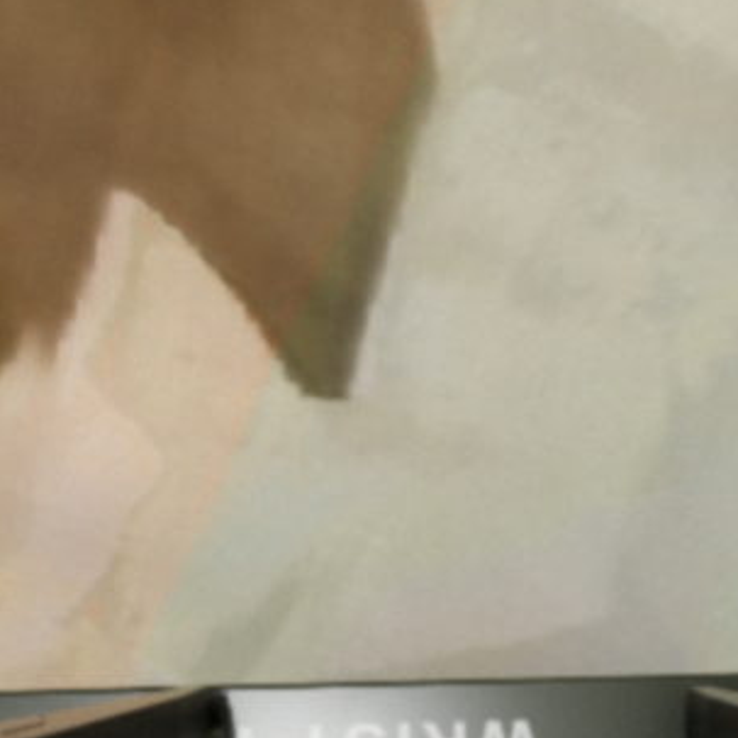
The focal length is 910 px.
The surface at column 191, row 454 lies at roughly 0.221m from the camera.
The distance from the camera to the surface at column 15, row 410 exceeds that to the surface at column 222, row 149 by 0.045m.
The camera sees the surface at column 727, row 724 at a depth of 0.130m.
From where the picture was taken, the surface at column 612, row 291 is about 0.190m away.
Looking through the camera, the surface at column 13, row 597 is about 0.250m away.
